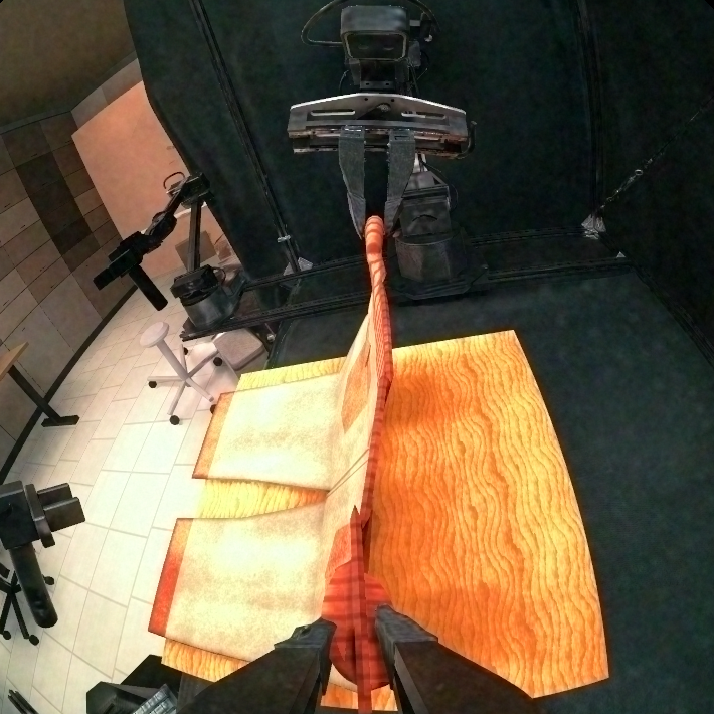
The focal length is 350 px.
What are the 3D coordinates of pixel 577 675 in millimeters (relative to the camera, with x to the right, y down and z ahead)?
(146, 206, 126)

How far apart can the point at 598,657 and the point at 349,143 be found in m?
0.408

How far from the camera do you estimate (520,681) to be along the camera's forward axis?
138mm

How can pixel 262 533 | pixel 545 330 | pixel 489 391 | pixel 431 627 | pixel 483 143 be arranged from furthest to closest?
pixel 483 143
pixel 545 330
pixel 489 391
pixel 262 533
pixel 431 627

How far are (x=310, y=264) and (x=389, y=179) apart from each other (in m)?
0.608

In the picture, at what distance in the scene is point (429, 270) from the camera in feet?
1.947

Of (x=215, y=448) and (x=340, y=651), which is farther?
(x=215, y=448)

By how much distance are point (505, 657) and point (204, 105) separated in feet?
3.187

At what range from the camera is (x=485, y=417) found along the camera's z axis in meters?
0.306

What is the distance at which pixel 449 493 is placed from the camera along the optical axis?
262 millimetres

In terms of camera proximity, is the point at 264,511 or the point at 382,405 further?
the point at 264,511

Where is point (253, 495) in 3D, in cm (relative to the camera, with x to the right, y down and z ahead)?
(-9.8, 13.2, 30.6)

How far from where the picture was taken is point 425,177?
1.805ft

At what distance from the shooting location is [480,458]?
27.8 centimetres

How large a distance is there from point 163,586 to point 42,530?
0.407 ft

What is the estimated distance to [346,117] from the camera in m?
0.254

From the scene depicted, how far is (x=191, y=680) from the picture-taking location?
0.768ft
